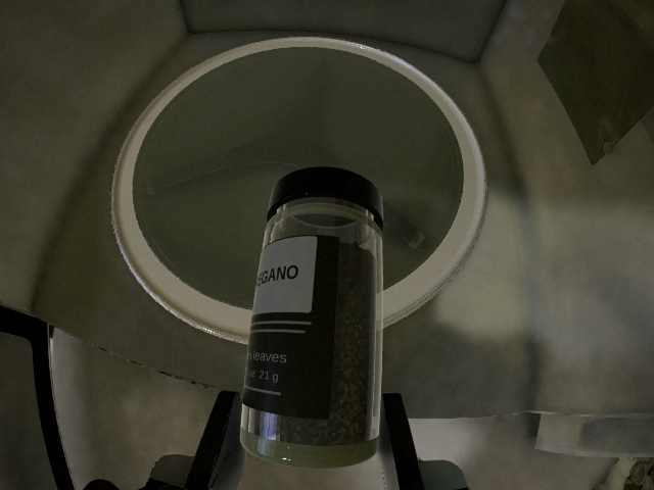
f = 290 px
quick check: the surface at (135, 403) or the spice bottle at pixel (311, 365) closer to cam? the spice bottle at pixel (311, 365)
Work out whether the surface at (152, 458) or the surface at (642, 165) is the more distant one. the surface at (152, 458)
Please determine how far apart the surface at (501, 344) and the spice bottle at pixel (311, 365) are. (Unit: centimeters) 13.4 cm
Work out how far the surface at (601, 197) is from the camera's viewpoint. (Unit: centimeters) 10.3 cm
